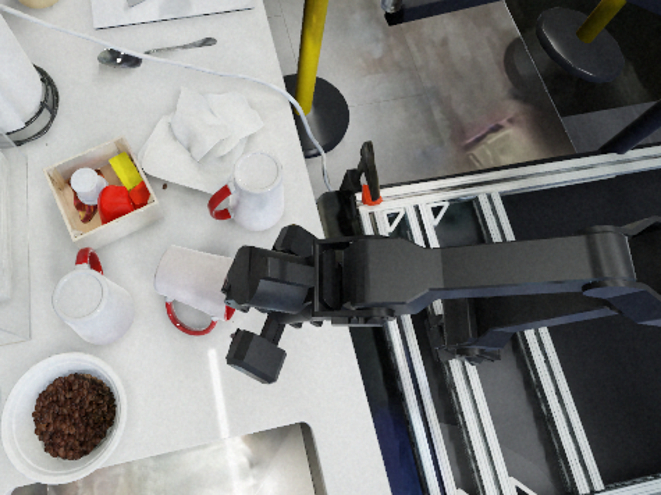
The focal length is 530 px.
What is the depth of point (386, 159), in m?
1.87
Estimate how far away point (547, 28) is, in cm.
207.8
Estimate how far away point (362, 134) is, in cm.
190.8
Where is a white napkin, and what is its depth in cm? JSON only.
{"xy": [178, 157], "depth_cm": 86.1}
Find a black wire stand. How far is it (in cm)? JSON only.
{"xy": [50, 81], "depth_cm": 90.7}
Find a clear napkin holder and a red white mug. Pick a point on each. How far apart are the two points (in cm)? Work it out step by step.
Clear napkin holder: pixel (14, 321), depth ~ 72.1 cm
Red white mug: pixel (196, 284), depth ~ 72.3 cm
Difference across the image ~ 25.3 cm
Depth difference = 72.3 - 72.1 = 0.2 cm
Straight-line distance = sqrt(difference across the image**2 + depth difference**2) = sqrt(25.3**2 + 0.2**2) = 25.3 cm
